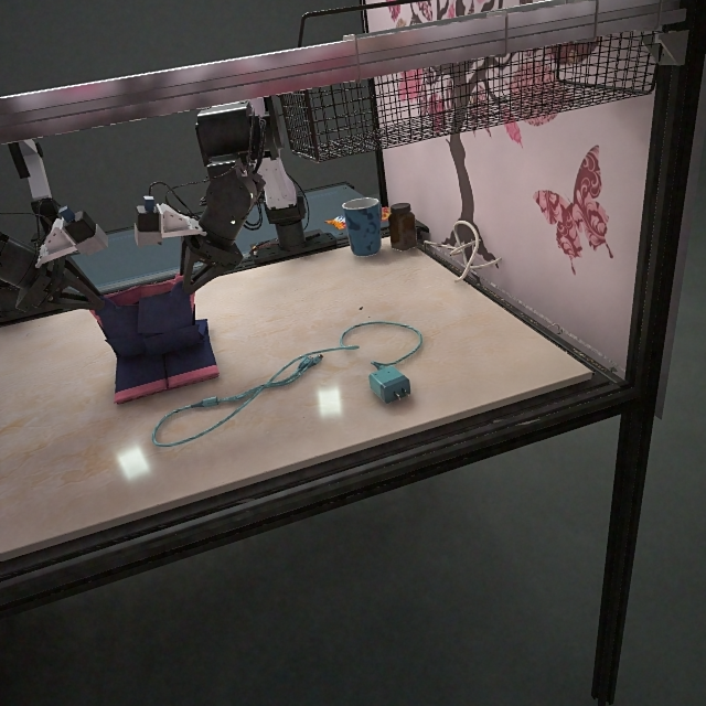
Based on this photo, what's the distance between the teal charging cable at [207, 403] and the navy blue folded fabric at [145, 321]? About 16.7 cm
the depth at the black wire basket at [342, 141]? About 64.5 cm
Which is the closer of the two, the teal charging cable at [207, 403] or the surface at [416, 563]? The teal charging cable at [207, 403]
Please report the distance between the lens and the navy blue folded fabric at [145, 321]. About 85.9 cm
Depth of the surface at [302, 216] from the viewer? About 129.0 cm
Could you estimate how much farther the surface at [137, 308] is from the camera than the surface at [222, 441]? About 12.2 cm
the depth at the surface at [137, 600]? About 147.3 cm
How far away from the viewer does the surface at [686, 570] sit? About 133.9 cm
